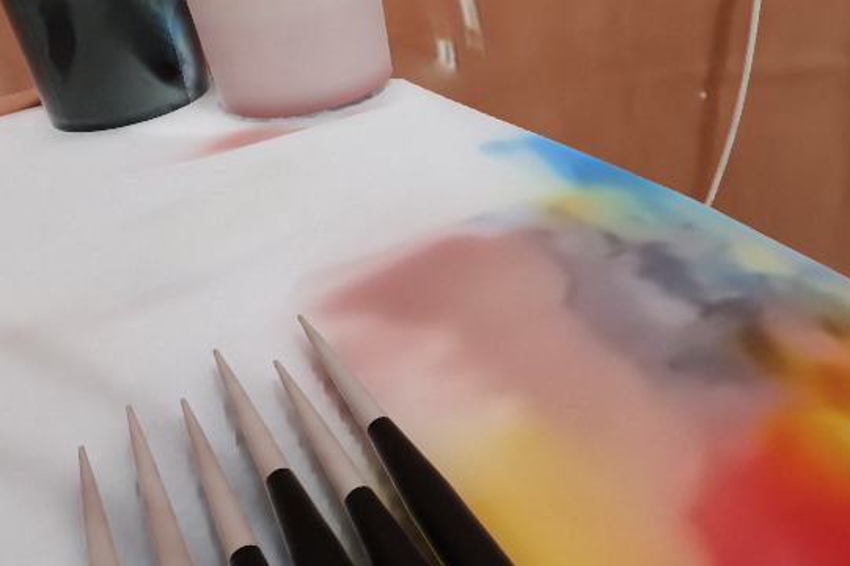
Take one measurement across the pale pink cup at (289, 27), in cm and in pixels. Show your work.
Actual span: about 6.6 cm
Opposite edges: (202, 45), (383, 9)
Span in pixels = sqrt((383 - 202)^2 + (45 - 9)^2) = 185 px
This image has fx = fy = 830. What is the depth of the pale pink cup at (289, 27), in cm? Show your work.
Distance = focal length * actual span / span in pixels = 830 * 6.6 / 185 = 29.6 cm
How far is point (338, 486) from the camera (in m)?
0.13
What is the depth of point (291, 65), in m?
0.29
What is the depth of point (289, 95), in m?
0.29
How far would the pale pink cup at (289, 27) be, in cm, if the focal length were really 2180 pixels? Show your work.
Distance = focal length * actual span / span in pixels = 2180 * 6.6 / 185 = 77.8 cm
